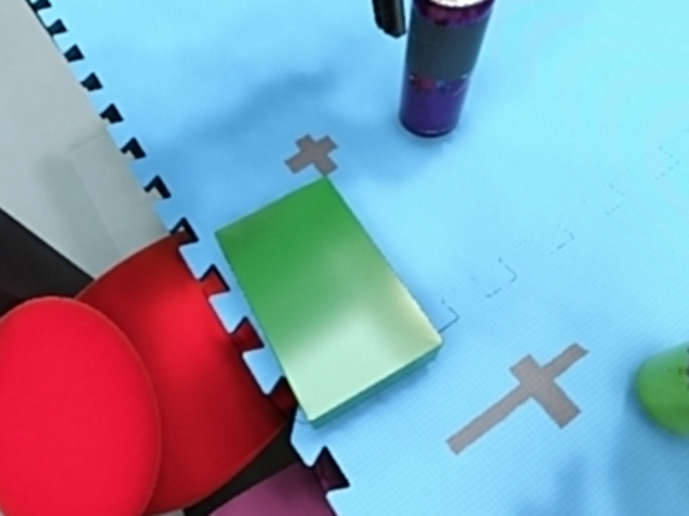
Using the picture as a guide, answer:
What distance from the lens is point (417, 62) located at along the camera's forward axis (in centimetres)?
37.2

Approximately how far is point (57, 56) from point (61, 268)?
761mm

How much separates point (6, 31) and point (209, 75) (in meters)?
0.972

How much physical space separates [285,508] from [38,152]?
2.968ft

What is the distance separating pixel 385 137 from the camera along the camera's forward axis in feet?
1.489

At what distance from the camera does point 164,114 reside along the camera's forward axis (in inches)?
18.57

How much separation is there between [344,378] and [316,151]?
8.75 inches

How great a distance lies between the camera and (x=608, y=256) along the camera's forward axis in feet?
1.321

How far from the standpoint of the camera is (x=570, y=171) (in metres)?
0.435

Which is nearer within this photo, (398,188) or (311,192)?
(311,192)

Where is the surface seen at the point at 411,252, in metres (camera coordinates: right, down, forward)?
(0.053, -0.006, 0.406)

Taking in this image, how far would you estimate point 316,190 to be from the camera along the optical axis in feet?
1.248

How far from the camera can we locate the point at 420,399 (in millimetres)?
360

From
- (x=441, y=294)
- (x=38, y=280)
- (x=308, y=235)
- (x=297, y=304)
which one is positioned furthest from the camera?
(x=38, y=280)

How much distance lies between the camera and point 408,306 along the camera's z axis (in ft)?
1.120

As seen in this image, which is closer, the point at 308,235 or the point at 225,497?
the point at 308,235

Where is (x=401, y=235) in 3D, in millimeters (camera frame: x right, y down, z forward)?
(45, -21, 412)
